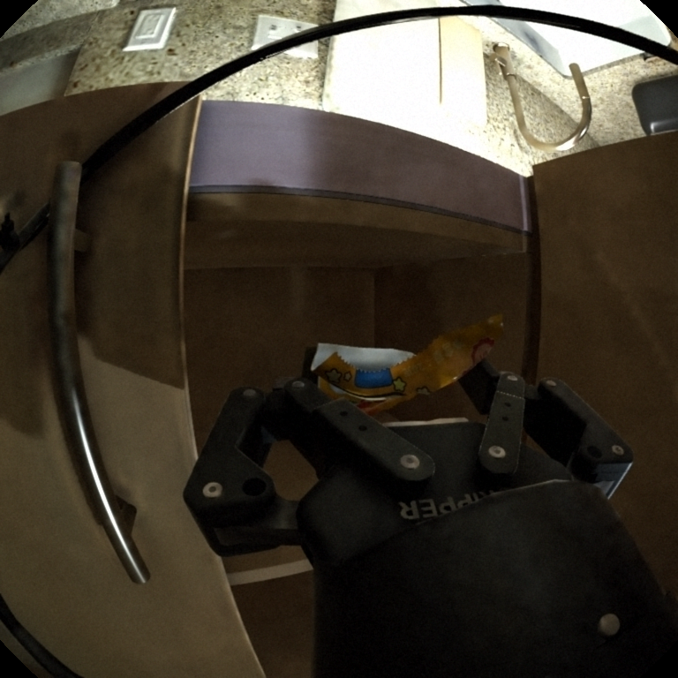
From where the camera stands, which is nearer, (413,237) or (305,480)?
(413,237)

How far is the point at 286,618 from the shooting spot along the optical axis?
1.209 feet

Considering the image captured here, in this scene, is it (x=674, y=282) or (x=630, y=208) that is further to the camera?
(x=630, y=208)

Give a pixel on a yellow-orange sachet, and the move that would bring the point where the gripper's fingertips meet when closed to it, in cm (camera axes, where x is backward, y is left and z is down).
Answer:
(400, 372), offset (4.5, 0.2, 0.4)

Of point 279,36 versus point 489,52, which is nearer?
point 279,36

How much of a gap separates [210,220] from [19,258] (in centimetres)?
10.5

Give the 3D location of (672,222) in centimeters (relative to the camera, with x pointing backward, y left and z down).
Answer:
(-10.3, -20.6, -7.2)

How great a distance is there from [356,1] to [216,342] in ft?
2.265

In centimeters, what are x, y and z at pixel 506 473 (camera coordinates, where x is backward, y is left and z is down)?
(-6.8, -4.3, 3.5)

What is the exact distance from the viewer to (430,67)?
17.42 inches

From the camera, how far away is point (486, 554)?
0.032 metres

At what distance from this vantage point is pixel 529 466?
7.6cm

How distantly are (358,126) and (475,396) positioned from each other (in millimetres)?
173

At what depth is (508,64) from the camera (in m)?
0.494

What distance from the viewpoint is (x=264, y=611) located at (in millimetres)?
379

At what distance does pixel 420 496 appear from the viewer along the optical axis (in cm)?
7.2

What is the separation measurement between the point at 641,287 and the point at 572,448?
137 mm

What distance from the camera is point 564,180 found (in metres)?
0.178
